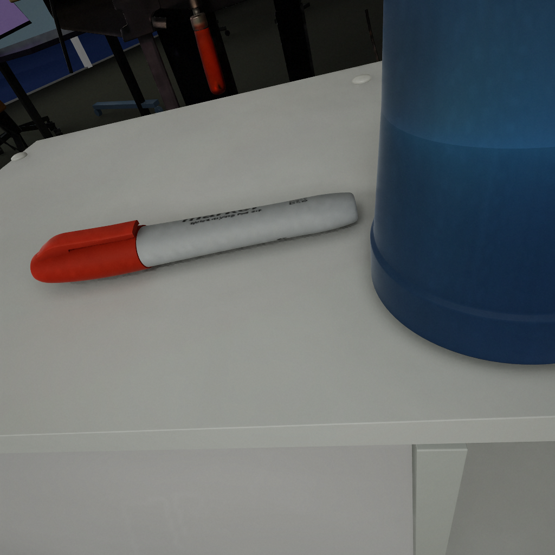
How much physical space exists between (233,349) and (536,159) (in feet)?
0.30

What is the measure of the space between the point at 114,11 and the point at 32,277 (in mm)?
502

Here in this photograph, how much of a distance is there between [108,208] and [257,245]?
0.361ft

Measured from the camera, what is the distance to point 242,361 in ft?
0.38

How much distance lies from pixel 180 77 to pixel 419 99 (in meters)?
0.58

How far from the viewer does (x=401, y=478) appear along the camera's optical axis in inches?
4.82

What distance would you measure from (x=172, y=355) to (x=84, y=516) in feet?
0.40

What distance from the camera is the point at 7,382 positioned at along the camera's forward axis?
134 mm

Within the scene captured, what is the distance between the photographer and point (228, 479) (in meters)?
0.14

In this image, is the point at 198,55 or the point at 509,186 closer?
the point at 509,186

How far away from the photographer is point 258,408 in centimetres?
10.4

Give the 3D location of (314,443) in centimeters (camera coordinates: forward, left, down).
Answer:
(10.4, -1.0, 4.5)

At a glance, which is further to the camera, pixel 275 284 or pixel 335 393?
pixel 275 284

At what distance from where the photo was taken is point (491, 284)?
0.08m

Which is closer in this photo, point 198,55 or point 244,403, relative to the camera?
point 244,403

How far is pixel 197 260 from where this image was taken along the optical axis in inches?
6.34

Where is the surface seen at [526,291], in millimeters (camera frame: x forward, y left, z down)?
(82, -53, 3)

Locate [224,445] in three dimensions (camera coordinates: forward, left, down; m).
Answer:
(0.109, 0.015, 0.048)

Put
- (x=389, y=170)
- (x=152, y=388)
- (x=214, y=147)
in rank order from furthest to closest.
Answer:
(x=214, y=147) > (x=152, y=388) > (x=389, y=170)

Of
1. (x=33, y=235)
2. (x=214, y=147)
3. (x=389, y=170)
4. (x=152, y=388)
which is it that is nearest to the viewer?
(x=389, y=170)

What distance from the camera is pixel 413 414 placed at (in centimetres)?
9.3

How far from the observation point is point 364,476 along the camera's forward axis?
0.405 ft

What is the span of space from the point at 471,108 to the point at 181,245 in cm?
10.9
